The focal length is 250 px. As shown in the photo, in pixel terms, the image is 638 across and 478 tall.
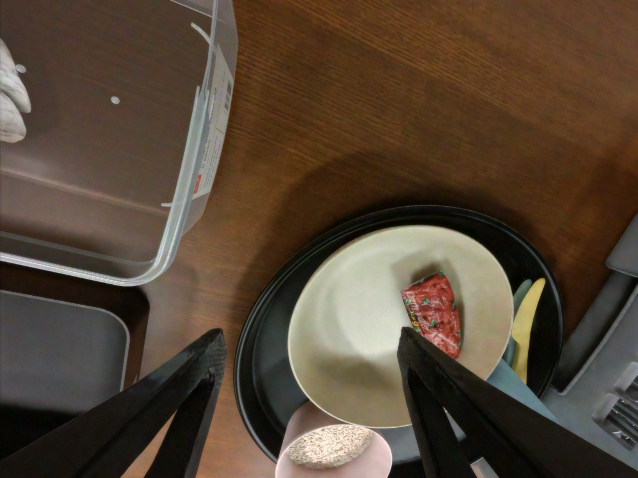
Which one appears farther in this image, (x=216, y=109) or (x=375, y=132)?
(x=375, y=132)

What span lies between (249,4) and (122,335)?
0.31 metres

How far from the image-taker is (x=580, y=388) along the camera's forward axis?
267 millimetres

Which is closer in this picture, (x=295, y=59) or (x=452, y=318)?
(x=295, y=59)

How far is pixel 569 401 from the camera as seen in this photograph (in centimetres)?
27.2

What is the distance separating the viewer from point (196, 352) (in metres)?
0.07

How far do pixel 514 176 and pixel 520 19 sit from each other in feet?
0.43

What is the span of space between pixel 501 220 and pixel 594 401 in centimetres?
21.2

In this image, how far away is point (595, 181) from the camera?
25.2 centimetres

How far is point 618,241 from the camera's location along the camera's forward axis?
0.900 ft

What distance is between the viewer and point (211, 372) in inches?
3.18

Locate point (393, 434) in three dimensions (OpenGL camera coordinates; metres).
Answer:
(0.094, -0.248, -0.311)

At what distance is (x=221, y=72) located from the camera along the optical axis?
139mm

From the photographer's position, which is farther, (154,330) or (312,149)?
(154,330)

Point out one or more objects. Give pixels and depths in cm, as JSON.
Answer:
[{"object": "yellow knife", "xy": [521, 351], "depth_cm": 27.8}]

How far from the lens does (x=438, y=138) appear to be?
0.23m

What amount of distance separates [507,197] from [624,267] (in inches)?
6.15

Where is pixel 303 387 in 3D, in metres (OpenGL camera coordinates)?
(-0.014, -0.130, -0.216)
